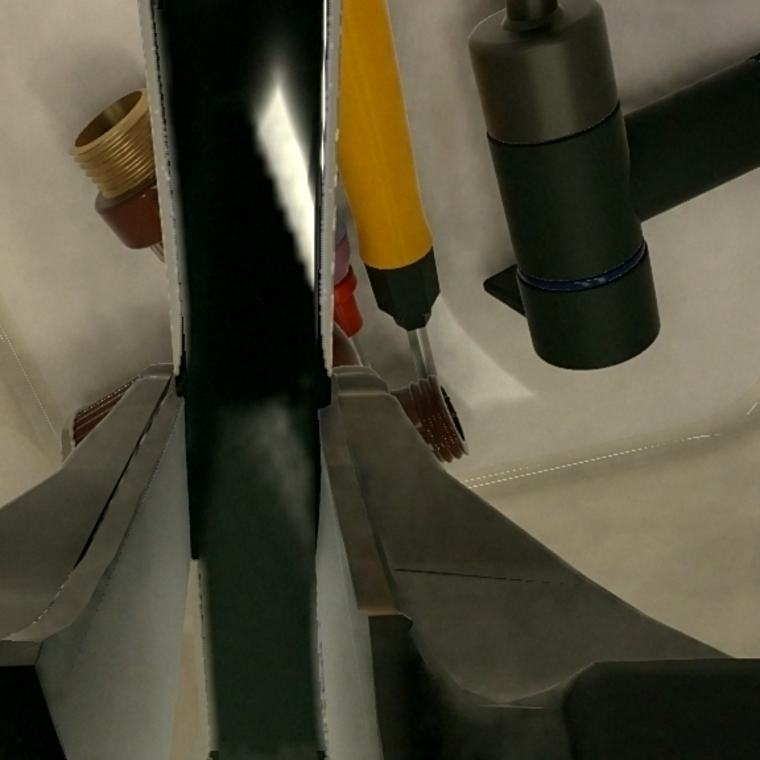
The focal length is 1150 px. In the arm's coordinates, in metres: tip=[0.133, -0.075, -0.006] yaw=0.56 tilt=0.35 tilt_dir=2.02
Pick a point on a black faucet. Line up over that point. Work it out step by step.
Black faucet: pixel (527, 49)
Going straight down, the gripper lands at: (251, 48)
Error right in the image ≈ 0.046 m
Error up in the image ≈ 0.005 m
Image right, in the arm's axes = (cos(yaw), sin(yaw)) = (cos(0.56), sin(0.56)) = (0.847, 0.531)
Image up, in the arm's axes = (-sin(yaw), cos(yaw)) = (-0.531, 0.847)
Move = error right × image right + error up × image up = 0.046 × (0.847, 0.531) + 0.005 × (-0.531, 0.847) = (0.036, 0.029) m
Goal = tip + move = (0.133, -0.075) + (0.036, 0.029) = (0.169, -0.046) m
Length of the move = √(0.036² + 0.029²) = 0.046 m
Lined up before moving (within 0.02 m)? 0.046 ≥ 0.02, so no
